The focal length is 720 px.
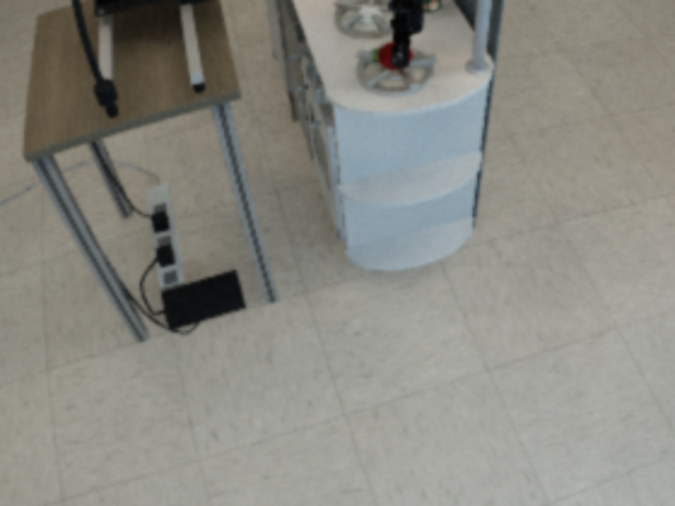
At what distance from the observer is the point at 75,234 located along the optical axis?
47.90 inches

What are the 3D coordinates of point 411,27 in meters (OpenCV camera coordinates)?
(0.105, -0.353, 1.082)

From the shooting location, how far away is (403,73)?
3.842 feet

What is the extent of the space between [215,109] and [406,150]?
0.409 m

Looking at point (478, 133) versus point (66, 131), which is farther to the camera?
point (478, 133)

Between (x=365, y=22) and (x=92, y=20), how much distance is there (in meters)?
0.507

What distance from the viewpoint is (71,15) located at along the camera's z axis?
1259 mm

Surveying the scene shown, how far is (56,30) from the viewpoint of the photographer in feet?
4.053

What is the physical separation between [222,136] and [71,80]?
28.6 centimetres

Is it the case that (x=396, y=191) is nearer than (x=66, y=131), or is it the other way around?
(x=66, y=131)

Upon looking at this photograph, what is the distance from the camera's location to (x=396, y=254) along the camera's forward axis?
1.528 m

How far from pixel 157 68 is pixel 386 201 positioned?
1.609 ft

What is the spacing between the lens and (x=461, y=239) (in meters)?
1.537

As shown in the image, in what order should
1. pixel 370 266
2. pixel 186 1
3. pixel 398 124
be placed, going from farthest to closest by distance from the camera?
pixel 370 266, pixel 398 124, pixel 186 1

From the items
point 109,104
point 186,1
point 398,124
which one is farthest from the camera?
point 398,124

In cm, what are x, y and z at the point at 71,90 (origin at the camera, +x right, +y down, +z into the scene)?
(-44.8, -26.8, 112.1)

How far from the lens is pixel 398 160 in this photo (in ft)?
4.485

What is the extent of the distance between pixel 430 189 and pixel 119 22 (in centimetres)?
66.3

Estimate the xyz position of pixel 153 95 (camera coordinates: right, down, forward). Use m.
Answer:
(-0.295, -0.246, 1.088)

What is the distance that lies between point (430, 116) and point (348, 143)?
6.21 inches

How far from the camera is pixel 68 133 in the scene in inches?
41.63

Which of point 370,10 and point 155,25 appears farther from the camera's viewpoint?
point 370,10

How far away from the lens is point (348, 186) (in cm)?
137.2
